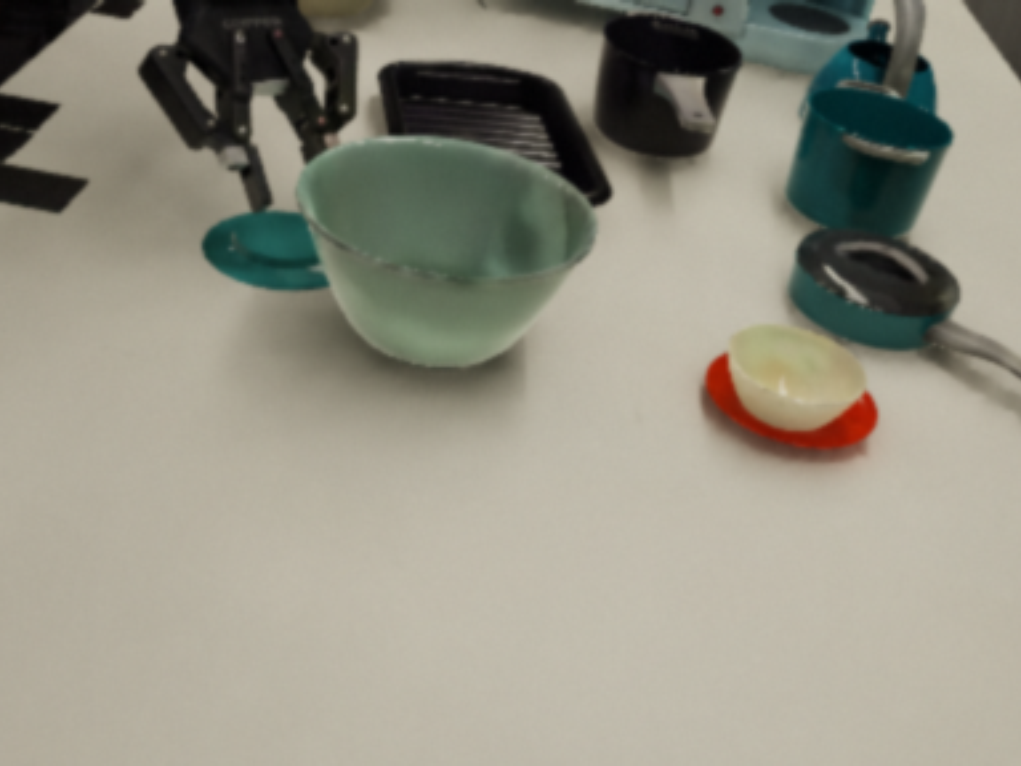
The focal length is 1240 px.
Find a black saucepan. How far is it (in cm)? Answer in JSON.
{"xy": [639, 91], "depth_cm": 97.4}
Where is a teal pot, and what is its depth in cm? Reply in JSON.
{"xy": [884, 155], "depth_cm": 88.9}
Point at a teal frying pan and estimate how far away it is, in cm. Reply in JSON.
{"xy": [836, 309], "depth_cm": 81.4}
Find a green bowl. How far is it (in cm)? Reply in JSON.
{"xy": [378, 214], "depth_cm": 75.3}
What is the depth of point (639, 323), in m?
0.795
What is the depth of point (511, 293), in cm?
64.8
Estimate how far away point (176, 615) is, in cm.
52.8
